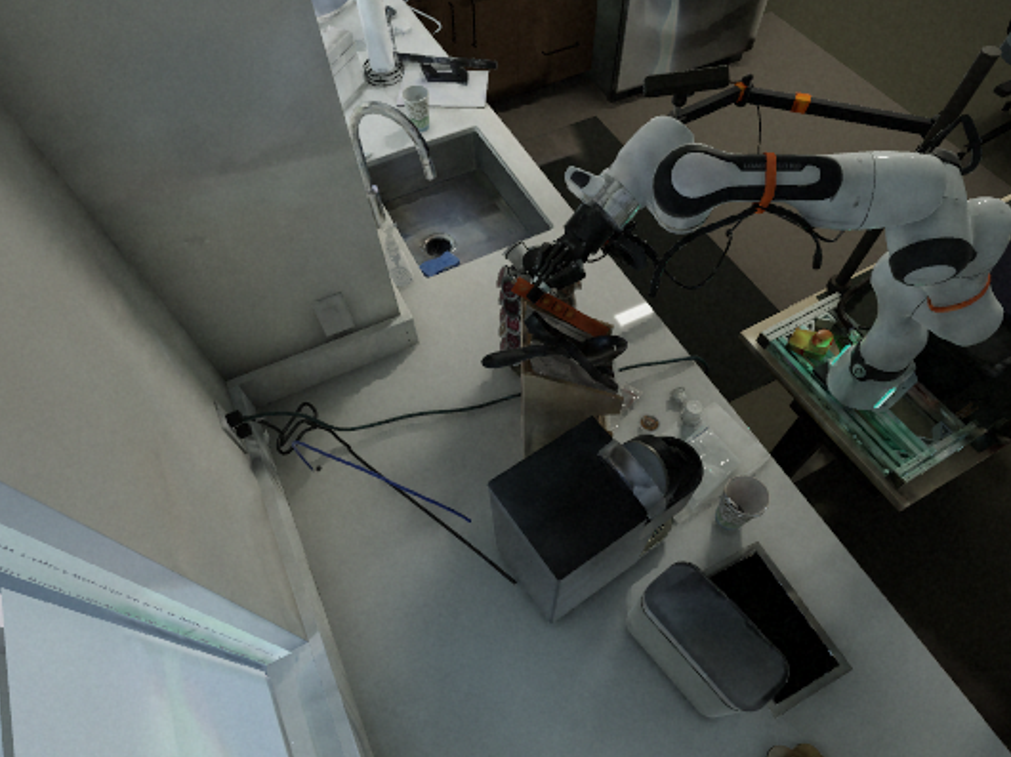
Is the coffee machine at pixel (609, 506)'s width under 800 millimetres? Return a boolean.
True
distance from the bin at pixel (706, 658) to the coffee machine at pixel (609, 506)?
286 millimetres or so.
